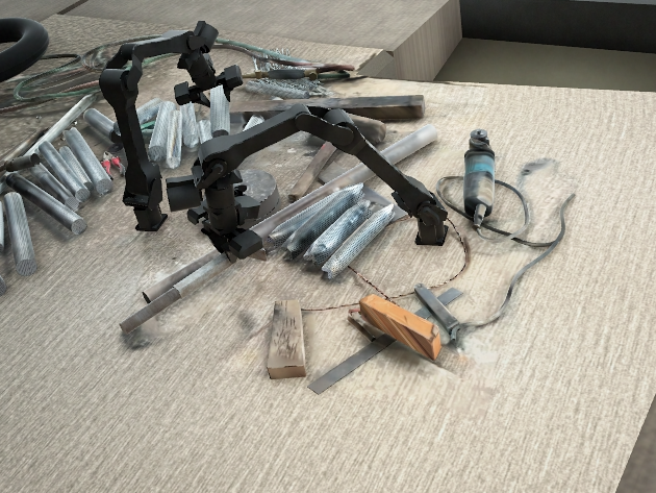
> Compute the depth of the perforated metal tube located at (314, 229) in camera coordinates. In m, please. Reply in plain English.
From the viewpoint of this photo, the perforated metal tube located at (314, 229) is 1.88 m away.
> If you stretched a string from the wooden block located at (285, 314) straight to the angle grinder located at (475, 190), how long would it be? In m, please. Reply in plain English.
In the real scene, the wooden block located at (285, 314) and the angle grinder located at (475, 190) are separated by 0.52 m, point to point.
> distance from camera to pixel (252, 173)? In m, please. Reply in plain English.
The depth of pixel (252, 173) is 2.09 m.
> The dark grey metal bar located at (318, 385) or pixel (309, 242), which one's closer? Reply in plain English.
Depth-wise, of pixel (309, 242) and the dark grey metal bar located at (318, 385), the nearer is the dark grey metal bar located at (318, 385).
